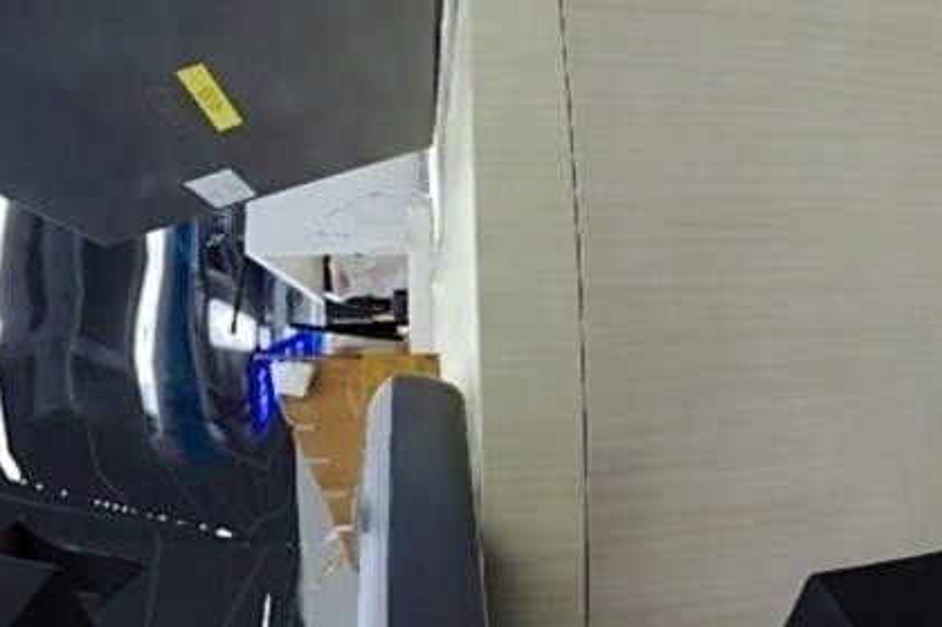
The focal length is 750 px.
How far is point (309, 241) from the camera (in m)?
0.981
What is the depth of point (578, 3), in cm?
18.9
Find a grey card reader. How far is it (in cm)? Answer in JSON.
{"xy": [439, 587], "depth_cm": 14.6}
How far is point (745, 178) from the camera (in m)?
0.182
